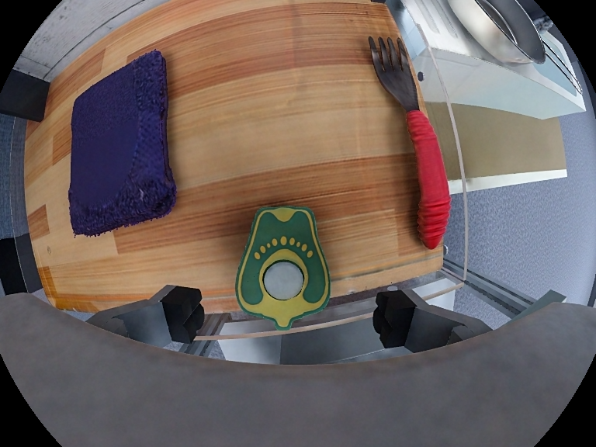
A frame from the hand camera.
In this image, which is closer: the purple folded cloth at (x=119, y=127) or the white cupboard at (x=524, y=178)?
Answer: the purple folded cloth
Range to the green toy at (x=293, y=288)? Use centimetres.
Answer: 10.2 centimetres
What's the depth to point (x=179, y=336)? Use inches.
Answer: 2.7 inches
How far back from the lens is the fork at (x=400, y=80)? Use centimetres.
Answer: 10.6 centimetres
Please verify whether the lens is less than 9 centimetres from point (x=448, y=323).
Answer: yes
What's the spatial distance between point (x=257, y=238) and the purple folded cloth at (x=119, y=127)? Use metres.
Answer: 0.113 metres
